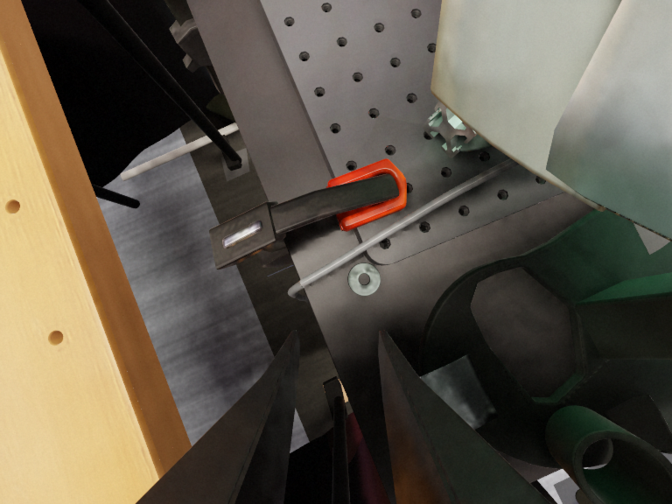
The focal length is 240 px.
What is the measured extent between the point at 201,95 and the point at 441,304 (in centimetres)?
115.9

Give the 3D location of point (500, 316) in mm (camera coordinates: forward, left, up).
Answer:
(148, -102, -40)

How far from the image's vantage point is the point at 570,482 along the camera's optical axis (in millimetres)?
930

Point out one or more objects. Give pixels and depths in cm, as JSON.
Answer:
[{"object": "washer", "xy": [359, 270], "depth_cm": 14.6}]

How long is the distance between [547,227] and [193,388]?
3.977 feet

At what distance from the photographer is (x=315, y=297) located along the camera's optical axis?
14.9 centimetres

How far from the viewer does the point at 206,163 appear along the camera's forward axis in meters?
1.03

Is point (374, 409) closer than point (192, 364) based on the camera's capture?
Yes

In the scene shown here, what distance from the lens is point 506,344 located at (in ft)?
0.48

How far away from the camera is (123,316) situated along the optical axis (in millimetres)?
147

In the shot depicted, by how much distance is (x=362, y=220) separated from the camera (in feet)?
0.42

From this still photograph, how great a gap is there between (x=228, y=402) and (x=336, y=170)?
1127 millimetres

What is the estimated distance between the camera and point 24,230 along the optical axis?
5.38 inches

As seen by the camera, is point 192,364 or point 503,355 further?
point 192,364

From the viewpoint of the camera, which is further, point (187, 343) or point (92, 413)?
point (187, 343)

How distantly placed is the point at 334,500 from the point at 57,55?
1.24 meters

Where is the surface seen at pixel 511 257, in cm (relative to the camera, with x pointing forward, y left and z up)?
(14.5, -10.7, -0.3)

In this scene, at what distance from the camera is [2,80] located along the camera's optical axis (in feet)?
0.47
